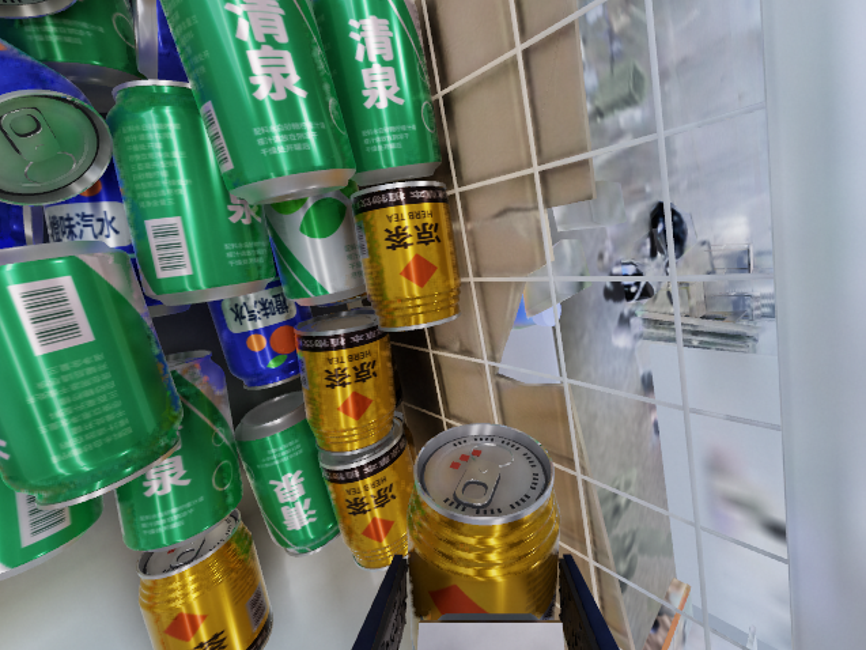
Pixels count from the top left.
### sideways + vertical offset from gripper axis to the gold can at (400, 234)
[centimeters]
4.9 cm to the left and 16.9 cm up

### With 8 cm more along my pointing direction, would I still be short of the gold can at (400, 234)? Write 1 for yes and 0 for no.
0

